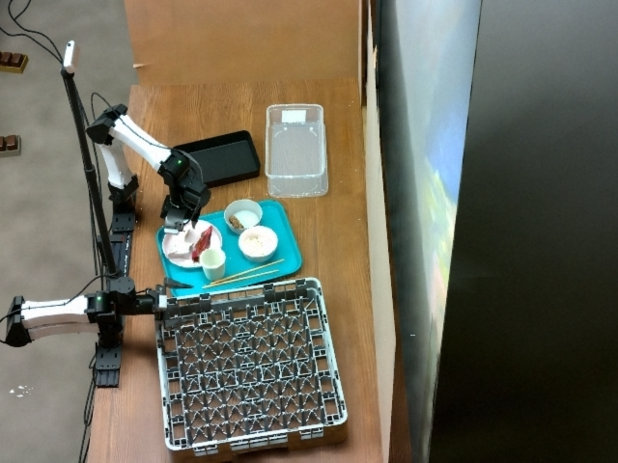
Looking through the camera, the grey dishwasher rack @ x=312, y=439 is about 3.1 m away.
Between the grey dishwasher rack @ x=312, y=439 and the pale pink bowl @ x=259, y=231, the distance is 0.7 m.
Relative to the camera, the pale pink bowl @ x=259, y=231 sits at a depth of 3.6 m.
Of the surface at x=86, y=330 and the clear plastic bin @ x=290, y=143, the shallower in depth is the surface at x=86, y=330.
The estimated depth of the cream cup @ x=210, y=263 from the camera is 3.5 m.
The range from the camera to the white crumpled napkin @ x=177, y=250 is 3.5 m.
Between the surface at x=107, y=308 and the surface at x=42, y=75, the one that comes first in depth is the surface at x=107, y=308.
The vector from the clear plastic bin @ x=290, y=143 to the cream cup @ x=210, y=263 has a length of 0.6 m.
